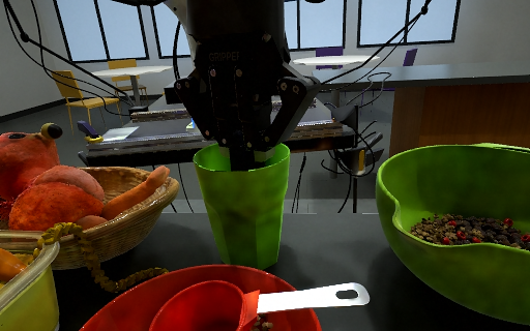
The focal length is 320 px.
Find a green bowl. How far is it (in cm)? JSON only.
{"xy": [499, 191], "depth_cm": 32.6}
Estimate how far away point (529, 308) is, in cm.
18.7
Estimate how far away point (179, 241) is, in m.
0.361
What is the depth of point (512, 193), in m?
0.319
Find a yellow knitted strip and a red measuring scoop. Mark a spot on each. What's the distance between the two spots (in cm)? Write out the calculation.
Yellow knitted strip: at (67, 228), depth ≈ 24.8 cm
Red measuring scoop: at (217, 301), depth ≈ 22.6 cm
Offset across the image ≈ 12.8 cm
Depth offset = 24.8 − 22.6 = 2.2 cm
Total distance = √(offset across the image² + depth offset²) = √(12.8² + 2.2²) = 13.0 cm
